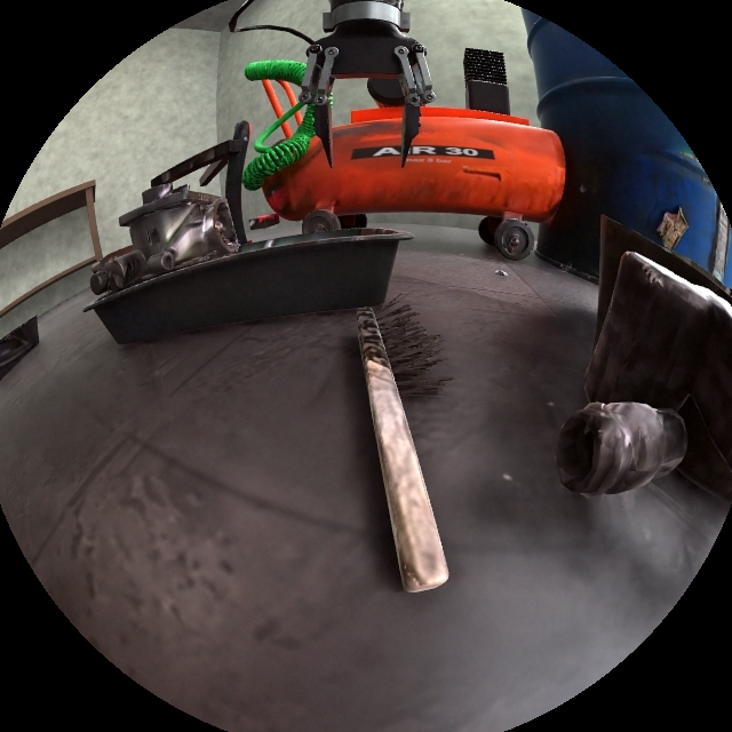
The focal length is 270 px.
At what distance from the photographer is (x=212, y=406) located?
138 mm

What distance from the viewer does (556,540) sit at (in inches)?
2.60

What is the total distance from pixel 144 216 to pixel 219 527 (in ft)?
1.038

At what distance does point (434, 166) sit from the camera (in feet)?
1.375

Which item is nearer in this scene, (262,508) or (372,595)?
(372,595)

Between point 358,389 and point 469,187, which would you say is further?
point 469,187

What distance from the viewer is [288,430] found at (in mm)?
123

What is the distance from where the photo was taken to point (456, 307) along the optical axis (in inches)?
9.87

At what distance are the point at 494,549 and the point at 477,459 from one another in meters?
0.041

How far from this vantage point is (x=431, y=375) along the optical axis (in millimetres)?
157

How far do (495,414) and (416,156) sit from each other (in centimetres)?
52.6

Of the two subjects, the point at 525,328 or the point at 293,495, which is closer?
the point at 293,495

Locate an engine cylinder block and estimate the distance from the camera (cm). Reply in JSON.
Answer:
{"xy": [208, 230], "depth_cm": 25.3}

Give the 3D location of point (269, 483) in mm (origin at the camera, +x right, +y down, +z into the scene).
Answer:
(-39, 48, 98)

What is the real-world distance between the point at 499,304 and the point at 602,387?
0.191 meters

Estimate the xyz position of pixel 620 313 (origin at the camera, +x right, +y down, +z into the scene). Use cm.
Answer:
(10.1, -2.1, 7.1)

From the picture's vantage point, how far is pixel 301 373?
0.538 feet

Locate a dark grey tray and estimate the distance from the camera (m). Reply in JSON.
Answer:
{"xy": [216, 291], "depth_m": 0.206}

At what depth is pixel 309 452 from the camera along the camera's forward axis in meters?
0.112

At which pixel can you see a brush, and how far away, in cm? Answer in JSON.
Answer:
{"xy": [418, 544], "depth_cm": 6.1}
